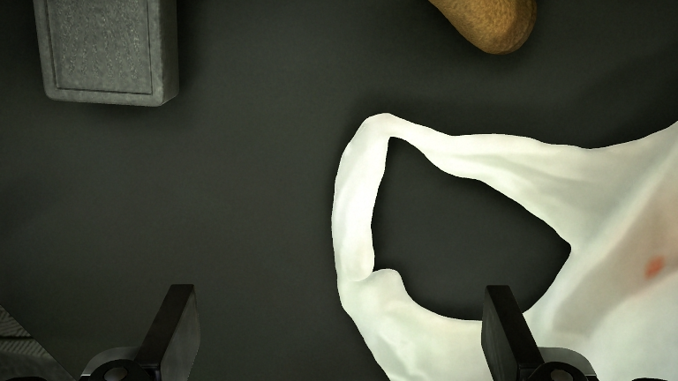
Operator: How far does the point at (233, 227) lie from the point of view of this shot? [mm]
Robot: 317 mm
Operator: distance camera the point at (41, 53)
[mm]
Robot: 254 mm
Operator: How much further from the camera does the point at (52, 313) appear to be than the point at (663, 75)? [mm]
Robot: 51 mm
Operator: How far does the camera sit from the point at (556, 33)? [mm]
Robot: 280 mm
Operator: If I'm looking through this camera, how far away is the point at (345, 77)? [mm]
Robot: 288 mm
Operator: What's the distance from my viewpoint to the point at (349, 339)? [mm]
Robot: 343 mm
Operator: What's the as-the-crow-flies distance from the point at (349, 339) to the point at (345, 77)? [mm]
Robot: 144 mm
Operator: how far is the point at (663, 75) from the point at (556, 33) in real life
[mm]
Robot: 54 mm
